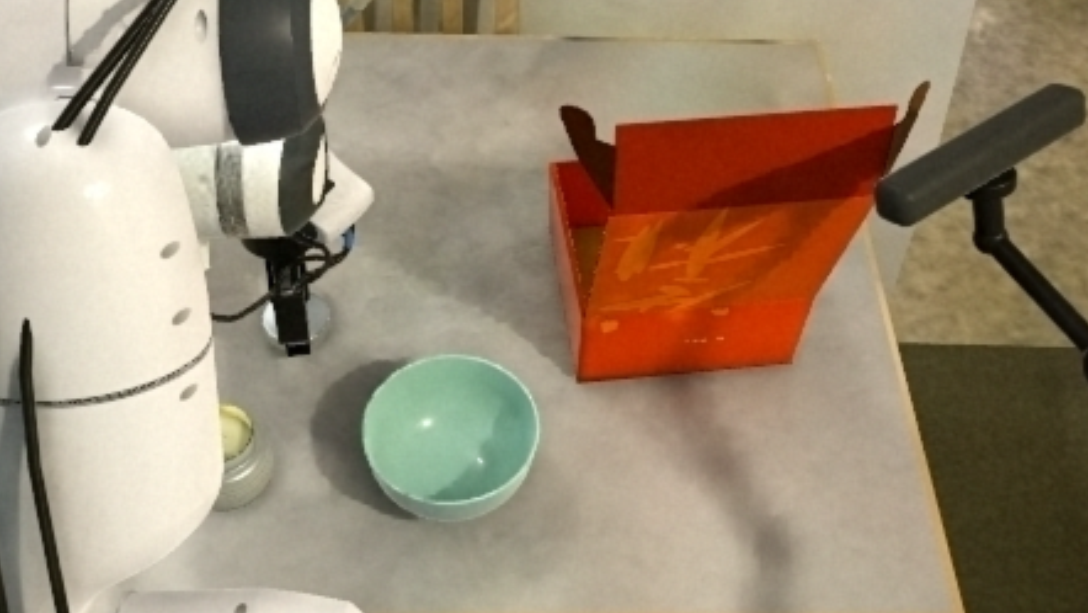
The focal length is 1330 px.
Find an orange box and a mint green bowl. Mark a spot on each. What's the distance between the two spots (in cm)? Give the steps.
Orange box: pixel (656, 222), depth ≈ 101.2 cm
Mint green bowl: pixel (441, 471), depth ≈ 117.0 cm
Difference across the image ≈ 28.3 cm
Depth difference = 117.0 - 101.2 = 15.8 cm
Distance = √(difference across the image² + depth difference²) = √(28.3² + 15.8²) = 32.4 cm
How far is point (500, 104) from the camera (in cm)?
150.8
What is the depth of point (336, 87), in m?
1.519
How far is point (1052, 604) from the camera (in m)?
1.926
